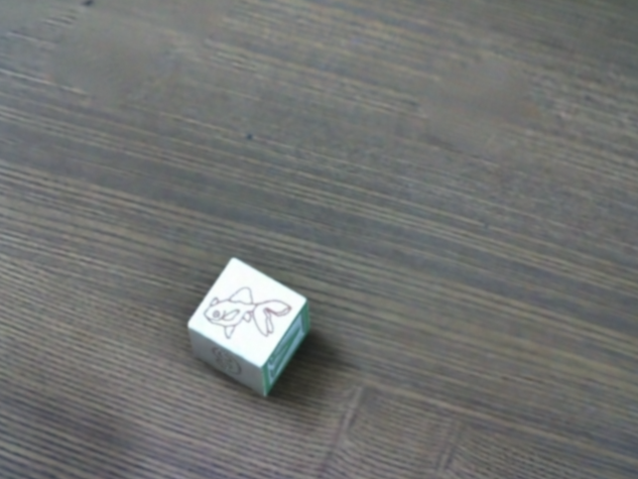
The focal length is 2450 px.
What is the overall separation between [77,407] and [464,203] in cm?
15.6

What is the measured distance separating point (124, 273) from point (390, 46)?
0.131 m

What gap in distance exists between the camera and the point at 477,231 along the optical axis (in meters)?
0.876

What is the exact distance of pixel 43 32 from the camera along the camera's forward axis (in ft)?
2.990

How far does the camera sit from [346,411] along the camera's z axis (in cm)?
85.0

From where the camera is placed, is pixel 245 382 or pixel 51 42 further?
pixel 51 42

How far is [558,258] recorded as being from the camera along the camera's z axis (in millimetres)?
871

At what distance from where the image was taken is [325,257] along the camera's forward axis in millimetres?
873

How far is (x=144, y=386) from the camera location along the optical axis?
85.5 cm

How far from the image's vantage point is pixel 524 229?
0.876 m

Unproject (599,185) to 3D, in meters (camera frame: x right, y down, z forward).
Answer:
(0.101, -0.020, 0.882)

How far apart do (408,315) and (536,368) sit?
0.049 metres

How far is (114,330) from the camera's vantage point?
864 mm

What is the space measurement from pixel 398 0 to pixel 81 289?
0.162 m

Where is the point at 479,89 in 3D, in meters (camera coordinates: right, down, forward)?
(0.059, -0.055, 0.898)
